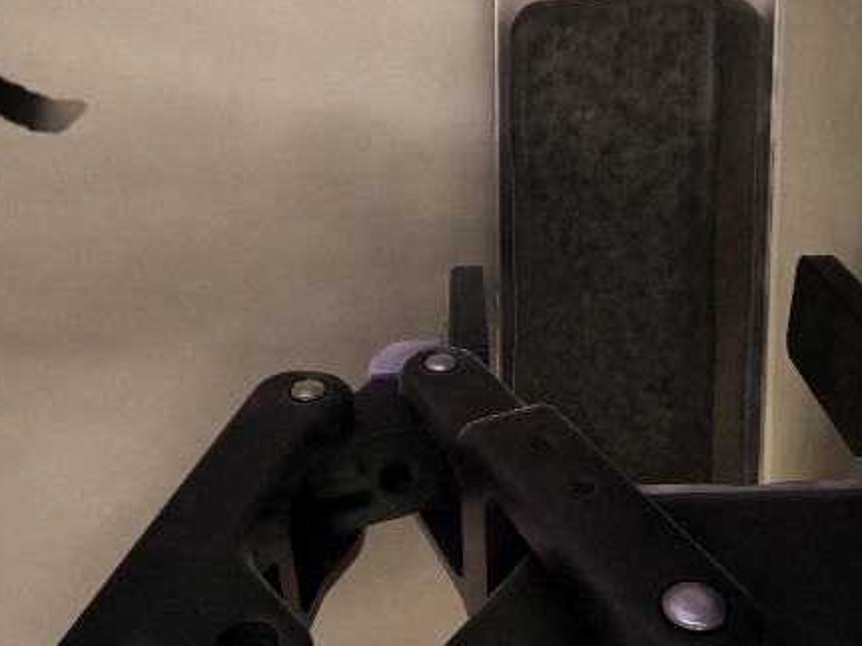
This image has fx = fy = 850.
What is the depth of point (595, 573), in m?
0.08
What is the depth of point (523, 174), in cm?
19.1
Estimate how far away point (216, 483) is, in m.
0.10
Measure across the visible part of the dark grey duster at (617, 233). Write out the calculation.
Actual size ≈ 5.5 cm
Edge pixels: (513, 233), (757, 233)
Size in pixels = 757 - 513 = 244 px
